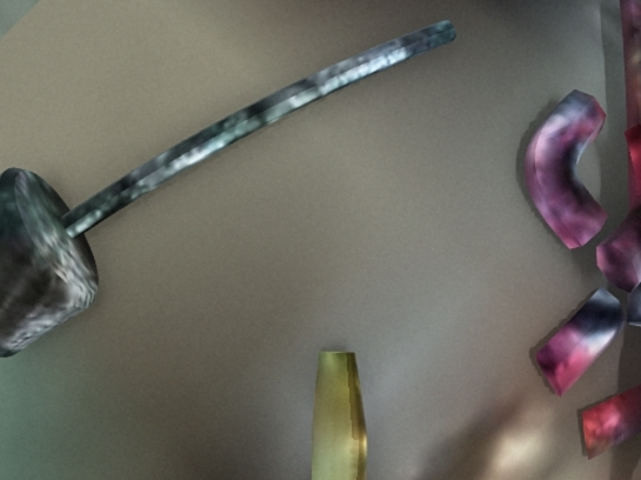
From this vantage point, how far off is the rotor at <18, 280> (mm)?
Measured from the camera, the rotor at <18, 280> is 77 mm away.
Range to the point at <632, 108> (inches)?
The point at <632, 108> sits 4.3 in from the camera.
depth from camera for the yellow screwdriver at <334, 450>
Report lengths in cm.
Relative to the camera, the yellow screwdriver at <334, 450> sits at a depth of 9.4 cm.
